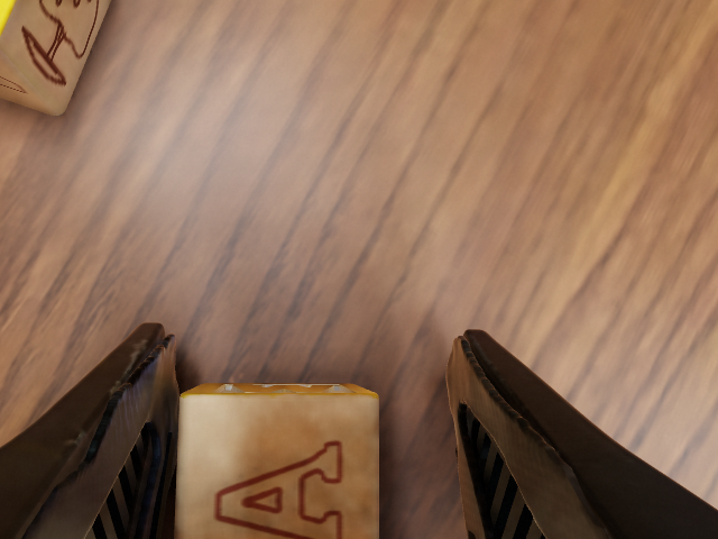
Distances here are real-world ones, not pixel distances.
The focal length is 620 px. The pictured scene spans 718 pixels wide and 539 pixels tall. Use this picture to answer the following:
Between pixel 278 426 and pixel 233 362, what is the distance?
33mm

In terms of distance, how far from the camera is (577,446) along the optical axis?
63 millimetres

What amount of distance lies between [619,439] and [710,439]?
0.020m

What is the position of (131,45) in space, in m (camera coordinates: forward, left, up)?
(0.123, 0.046, 0.045)

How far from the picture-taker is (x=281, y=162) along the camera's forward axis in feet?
0.408

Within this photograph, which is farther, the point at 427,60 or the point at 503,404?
the point at 427,60

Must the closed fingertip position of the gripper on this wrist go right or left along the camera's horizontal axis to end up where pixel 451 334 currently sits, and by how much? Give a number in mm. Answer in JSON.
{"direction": "right", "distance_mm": 26}

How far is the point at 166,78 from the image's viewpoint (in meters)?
0.123

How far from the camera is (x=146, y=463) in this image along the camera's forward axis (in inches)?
3.52

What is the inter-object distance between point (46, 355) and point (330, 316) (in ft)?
0.177

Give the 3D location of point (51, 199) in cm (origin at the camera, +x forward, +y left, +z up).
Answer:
(11.7, 6.0, 1.4)

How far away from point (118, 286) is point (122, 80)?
0.137ft

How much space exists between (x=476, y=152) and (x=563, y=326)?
40 millimetres

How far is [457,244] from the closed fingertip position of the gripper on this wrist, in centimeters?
4.2

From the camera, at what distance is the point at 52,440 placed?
0.062 m

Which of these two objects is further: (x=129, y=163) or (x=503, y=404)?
(x=129, y=163)

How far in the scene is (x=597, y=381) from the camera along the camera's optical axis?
5.01 inches

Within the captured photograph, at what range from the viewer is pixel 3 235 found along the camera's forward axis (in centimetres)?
11.5

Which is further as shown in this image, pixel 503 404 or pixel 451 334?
pixel 451 334

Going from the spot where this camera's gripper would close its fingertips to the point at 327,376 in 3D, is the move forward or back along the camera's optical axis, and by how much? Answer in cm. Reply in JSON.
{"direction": "forward", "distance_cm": 1.8}

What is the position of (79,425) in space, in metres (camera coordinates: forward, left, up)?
(0.065, 0.030, -0.017)

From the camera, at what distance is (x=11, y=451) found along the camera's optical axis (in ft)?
0.196

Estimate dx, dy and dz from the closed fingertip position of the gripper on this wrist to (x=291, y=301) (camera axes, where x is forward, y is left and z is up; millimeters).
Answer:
(19, 6, 8)

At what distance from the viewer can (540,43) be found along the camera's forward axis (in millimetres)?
136
